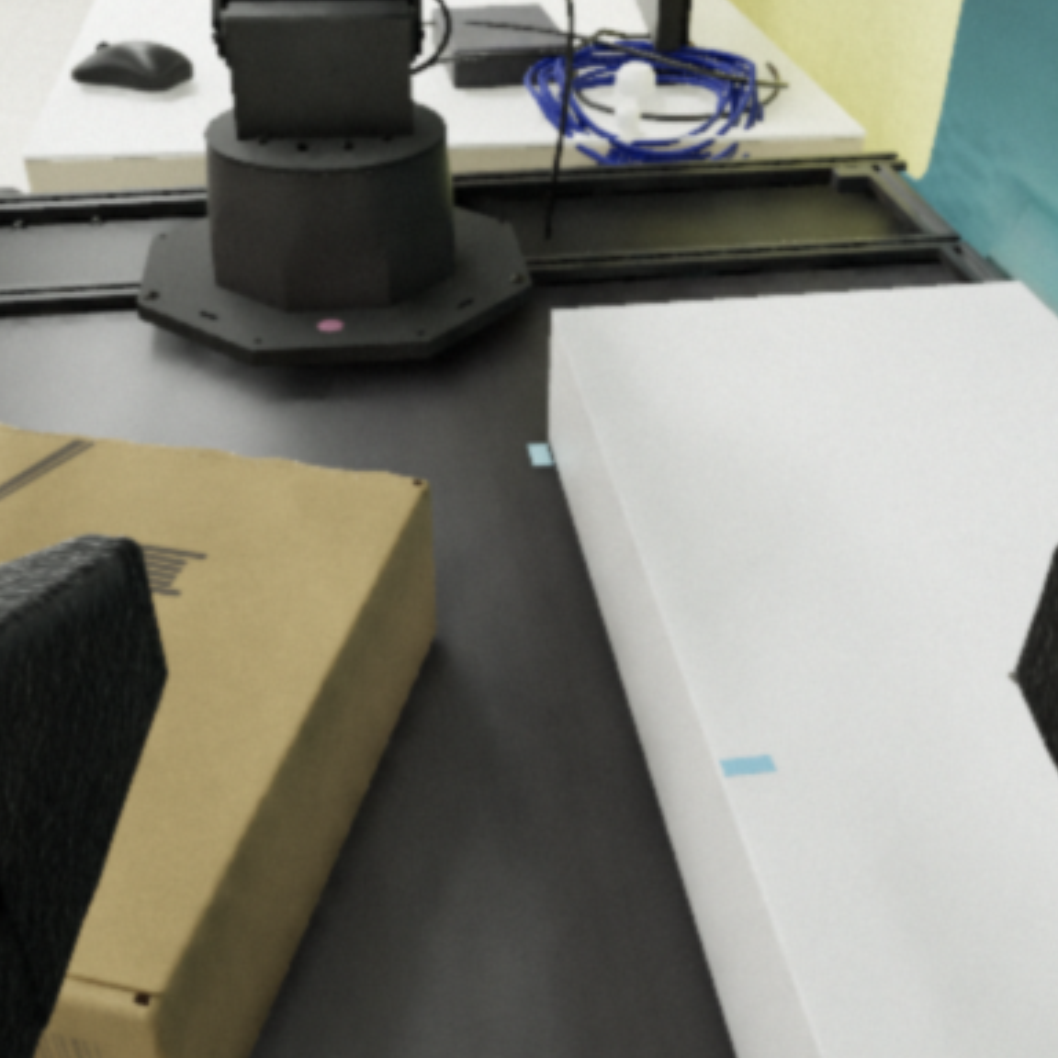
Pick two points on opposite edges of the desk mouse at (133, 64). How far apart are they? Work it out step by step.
True size ≈ 9.6 cm
Edges: (86, 57), (192, 73)
Size in the image = √((192 - 86)² + (73 - 57)²) = 107 px
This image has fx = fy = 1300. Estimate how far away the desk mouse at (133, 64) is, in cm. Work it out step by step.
Distance from the camera = focal length × true size / size in the image = 1300 × 9.6 / 107 = 116.6 cm
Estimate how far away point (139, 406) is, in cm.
62.5
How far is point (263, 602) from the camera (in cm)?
39.3
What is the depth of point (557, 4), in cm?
141.7
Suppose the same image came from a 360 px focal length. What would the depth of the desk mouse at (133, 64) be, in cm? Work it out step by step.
Distance from the camera = focal length × true size / size in the image = 360 × 9.6 / 107 = 32.3 cm
